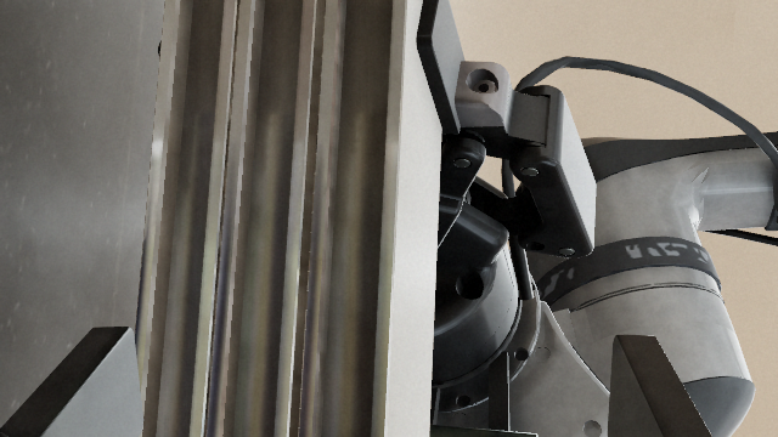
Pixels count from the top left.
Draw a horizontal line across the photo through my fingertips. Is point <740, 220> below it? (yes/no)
No.
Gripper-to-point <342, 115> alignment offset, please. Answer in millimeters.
Left 12 mm, up 35 mm.
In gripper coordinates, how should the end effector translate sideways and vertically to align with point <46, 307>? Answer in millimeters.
Left 162 mm, down 80 mm.
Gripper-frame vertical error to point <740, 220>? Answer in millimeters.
Down 74 mm.
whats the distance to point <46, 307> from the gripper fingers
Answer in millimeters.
~260 mm.
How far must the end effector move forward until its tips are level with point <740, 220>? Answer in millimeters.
~315 mm.
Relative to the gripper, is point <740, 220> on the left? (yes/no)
No.
